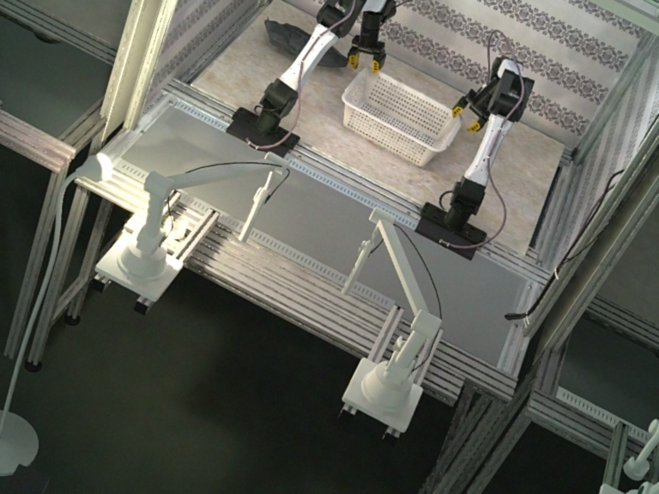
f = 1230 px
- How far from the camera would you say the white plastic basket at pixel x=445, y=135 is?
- About 3.80 meters
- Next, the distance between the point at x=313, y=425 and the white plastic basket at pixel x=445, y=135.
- About 1.00 meters
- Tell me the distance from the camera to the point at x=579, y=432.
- About 3.10 meters
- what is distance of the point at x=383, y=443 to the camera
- About 3.92 meters
